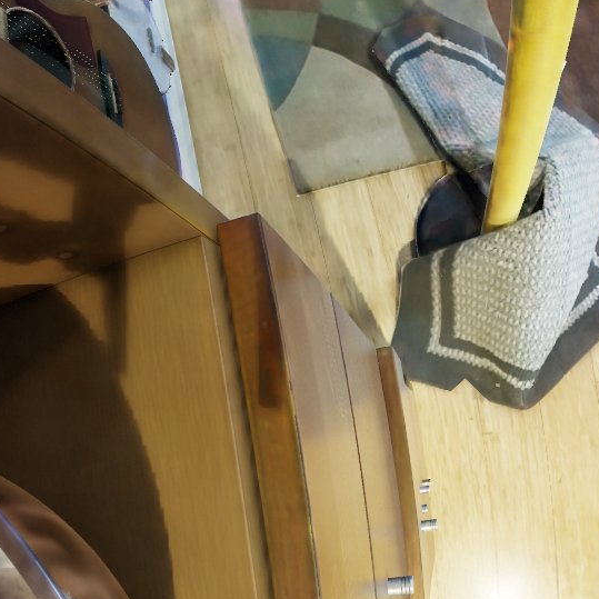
the depth at the grey rug at pixel column 493, row 296? (in metres) Just the number.
1.104
the depth at the spot at column 300, row 423? (in metres) Just the number.
0.179
the depth at the barrier post at pixel column 532, row 78? (in metres) Just the number.
0.573
